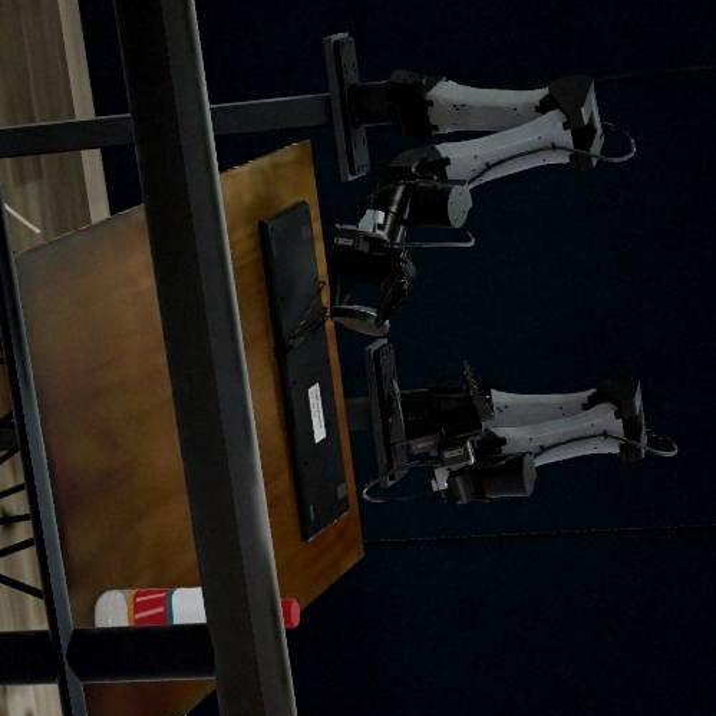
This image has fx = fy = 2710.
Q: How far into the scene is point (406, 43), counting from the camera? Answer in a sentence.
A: I'd say 15.5 ft.
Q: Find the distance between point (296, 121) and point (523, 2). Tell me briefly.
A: Somewhere around 2.6 ft.
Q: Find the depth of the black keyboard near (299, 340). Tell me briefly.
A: Close to 11.9 ft.
